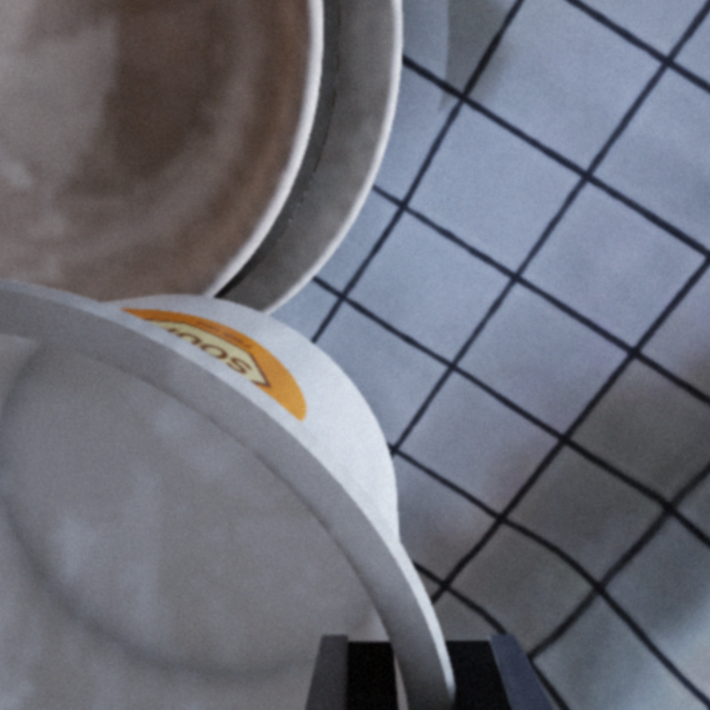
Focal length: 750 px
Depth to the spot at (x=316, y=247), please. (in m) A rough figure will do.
about 0.22m
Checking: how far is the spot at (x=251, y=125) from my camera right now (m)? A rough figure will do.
about 0.21m
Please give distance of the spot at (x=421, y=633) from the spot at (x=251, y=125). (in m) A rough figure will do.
about 0.16m
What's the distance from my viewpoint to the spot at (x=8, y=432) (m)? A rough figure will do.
about 0.19m
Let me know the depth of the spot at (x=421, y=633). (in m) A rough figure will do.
about 0.11m
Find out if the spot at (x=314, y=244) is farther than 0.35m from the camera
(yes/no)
no
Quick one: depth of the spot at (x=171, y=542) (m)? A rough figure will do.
about 0.20m
